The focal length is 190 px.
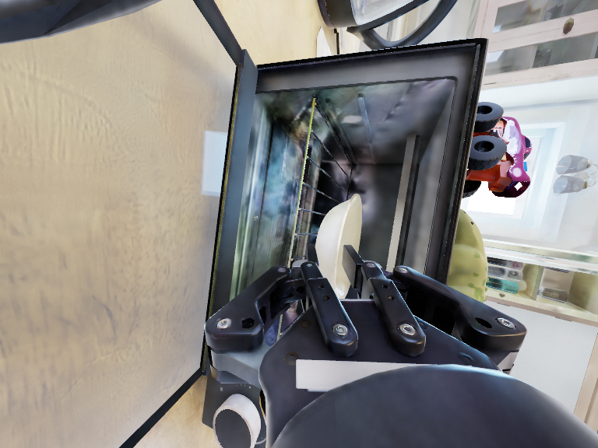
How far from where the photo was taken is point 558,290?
1.22 metres

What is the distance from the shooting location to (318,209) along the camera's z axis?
0.38 meters

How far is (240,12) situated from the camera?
0.613ft

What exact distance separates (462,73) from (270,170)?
179 millimetres

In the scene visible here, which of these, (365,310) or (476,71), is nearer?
(365,310)

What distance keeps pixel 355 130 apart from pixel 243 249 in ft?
0.63

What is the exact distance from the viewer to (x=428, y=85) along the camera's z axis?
5.74 inches

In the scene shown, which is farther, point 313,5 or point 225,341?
point 313,5

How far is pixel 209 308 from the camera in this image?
16.2 cm

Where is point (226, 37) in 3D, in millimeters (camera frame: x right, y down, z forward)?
(-53, -136, 136)

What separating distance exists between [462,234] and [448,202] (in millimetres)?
99

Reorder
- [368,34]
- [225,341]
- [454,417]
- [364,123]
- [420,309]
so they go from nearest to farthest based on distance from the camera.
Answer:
[454,417]
[225,341]
[420,309]
[364,123]
[368,34]

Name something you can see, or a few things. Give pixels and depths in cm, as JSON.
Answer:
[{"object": "toaster oven wire rack", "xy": [295, 222], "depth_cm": 17.4}]

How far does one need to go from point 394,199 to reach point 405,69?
206 mm

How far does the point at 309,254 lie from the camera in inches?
5.76

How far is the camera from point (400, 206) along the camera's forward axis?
0.718 ft

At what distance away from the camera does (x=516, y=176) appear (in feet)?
0.45

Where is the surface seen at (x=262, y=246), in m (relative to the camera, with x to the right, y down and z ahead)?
(-0.044, 0.028, 0.230)
